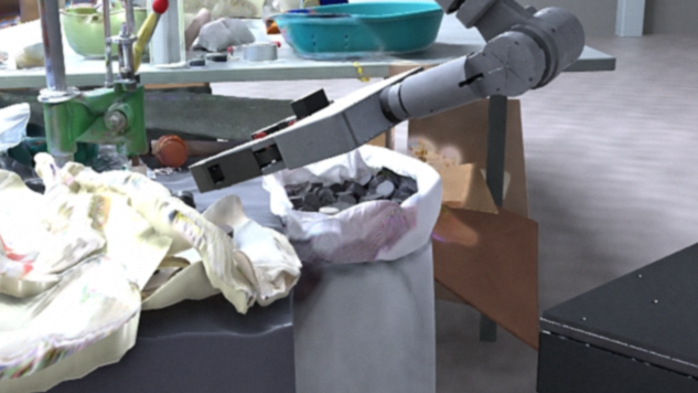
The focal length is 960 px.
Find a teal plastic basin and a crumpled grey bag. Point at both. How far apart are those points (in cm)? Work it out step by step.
Teal plastic basin: at (393, 25), depth ~ 191.6 cm
Crumpled grey bag: at (226, 38), depth ~ 213.9 cm
Difference in the image plane ~ 33.5 cm
Depth difference = 213.9 - 191.6 = 22.3 cm
Total distance = sqrt(difference in the image plane**2 + depth difference**2) = sqrt(33.5**2 + 22.3**2) = 40.2 cm
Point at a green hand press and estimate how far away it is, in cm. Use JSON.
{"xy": [114, 109], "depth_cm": 142.2}
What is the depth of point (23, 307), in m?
1.121
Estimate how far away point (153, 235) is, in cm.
111.6
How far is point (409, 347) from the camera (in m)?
1.605
